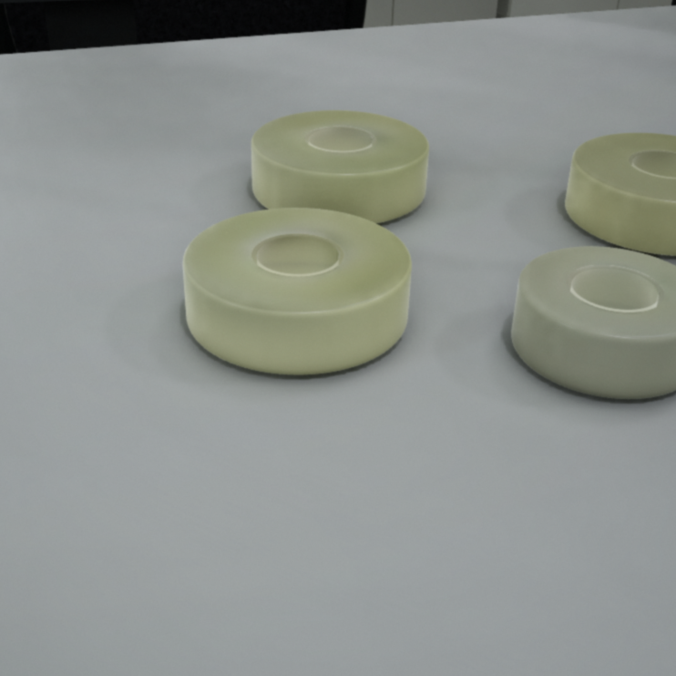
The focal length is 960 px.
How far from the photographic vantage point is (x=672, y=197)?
28.6 centimetres

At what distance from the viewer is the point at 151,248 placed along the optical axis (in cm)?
29.1

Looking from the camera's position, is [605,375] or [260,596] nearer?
[260,596]

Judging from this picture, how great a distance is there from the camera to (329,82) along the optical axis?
1.415 ft

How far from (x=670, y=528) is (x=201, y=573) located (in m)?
0.093

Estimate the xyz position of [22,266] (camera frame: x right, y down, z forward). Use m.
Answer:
(-0.092, -0.021, 0.279)

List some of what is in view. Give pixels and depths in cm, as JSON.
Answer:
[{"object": "yellow disc", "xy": [343, 149], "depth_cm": 33.3}, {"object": "small pale ring", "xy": [637, 328], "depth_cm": 22.3}]

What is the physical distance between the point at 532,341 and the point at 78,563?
4.65 inches

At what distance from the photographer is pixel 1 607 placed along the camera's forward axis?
17.2cm

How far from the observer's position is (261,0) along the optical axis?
45.65 inches

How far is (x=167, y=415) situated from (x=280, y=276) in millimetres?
45

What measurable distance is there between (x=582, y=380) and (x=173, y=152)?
0.192 m

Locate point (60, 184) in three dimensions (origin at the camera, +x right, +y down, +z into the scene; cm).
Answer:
(-9.5, -5.3, 32.9)

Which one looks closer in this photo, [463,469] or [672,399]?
[463,469]

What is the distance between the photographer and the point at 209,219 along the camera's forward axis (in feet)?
1.014

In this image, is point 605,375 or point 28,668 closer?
point 28,668

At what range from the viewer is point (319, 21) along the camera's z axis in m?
1.184

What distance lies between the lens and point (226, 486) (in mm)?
201
